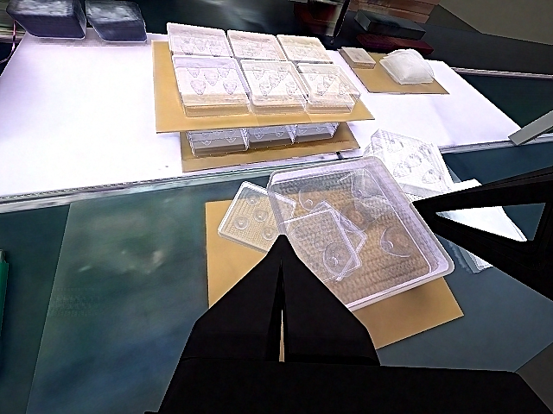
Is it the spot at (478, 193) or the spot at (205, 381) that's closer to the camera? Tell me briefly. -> Looks like the spot at (205, 381).
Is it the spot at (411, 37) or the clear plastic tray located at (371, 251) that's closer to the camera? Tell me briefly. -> Looks like the clear plastic tray located at (371, 251).
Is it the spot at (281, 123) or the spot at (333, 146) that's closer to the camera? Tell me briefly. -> Looks like the spot at (281, 123).
